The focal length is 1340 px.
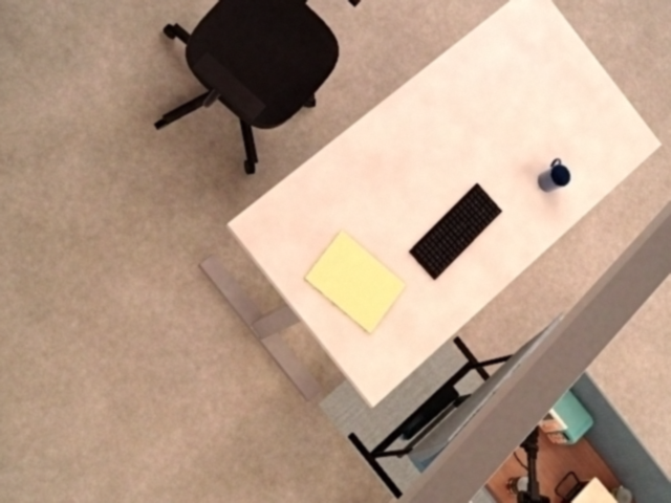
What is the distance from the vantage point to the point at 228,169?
504.4 cm

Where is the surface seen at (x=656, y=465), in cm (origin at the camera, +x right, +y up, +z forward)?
(104.1, -69.5, 434.2)

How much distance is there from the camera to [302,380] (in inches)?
194.61

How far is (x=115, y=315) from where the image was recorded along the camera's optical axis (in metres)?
4.79

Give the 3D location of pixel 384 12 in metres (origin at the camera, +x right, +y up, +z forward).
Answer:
(0.197, 0.966, 5.401)

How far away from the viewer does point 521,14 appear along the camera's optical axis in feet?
15.63

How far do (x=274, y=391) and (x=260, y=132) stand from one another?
0.99m

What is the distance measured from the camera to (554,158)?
4692 mm

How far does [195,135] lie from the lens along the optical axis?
16.489 feet

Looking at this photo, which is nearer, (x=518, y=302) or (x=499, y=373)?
(x=499, y=373)

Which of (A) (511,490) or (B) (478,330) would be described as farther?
(B) (478,330)

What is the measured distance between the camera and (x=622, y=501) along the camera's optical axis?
4.53 metres

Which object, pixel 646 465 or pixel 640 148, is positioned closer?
pixel 646 465

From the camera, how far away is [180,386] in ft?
15.82

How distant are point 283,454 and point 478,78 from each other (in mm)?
1530

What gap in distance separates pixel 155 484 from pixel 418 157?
1475 mm

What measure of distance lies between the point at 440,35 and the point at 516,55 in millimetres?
797
